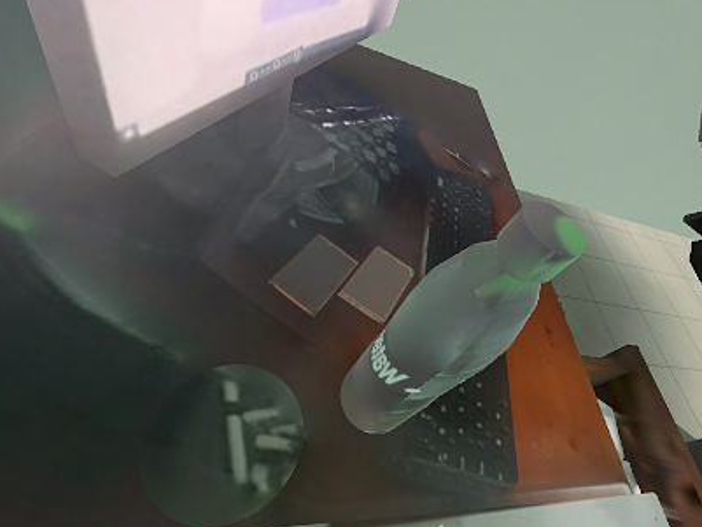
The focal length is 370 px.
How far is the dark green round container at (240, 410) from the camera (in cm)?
25.9
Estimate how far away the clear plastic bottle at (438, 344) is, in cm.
21.1
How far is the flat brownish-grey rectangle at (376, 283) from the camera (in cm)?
42.9
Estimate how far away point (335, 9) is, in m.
0.37
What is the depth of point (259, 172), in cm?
44.2
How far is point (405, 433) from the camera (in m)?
0.33
